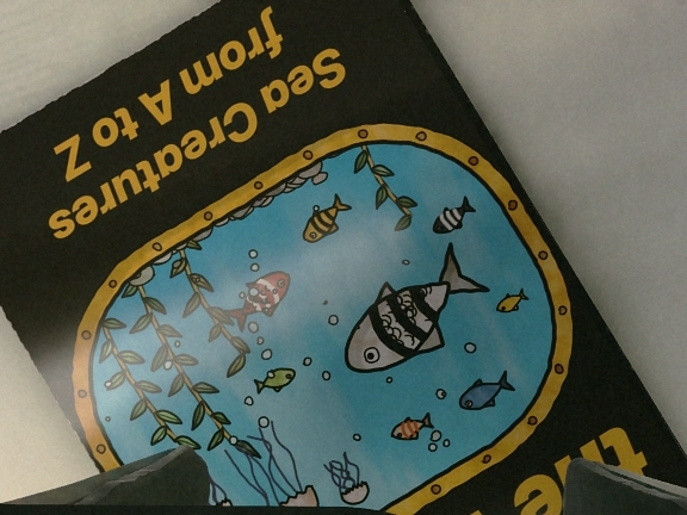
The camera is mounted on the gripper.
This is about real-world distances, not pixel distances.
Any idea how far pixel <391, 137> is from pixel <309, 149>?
21 mm.
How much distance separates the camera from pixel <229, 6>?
198 mm.
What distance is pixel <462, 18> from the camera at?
215 mm.
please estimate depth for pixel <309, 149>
197 mm.
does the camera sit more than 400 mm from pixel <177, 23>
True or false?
False.
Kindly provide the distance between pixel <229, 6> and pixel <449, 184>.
72 mm.
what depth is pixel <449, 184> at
196 mm.
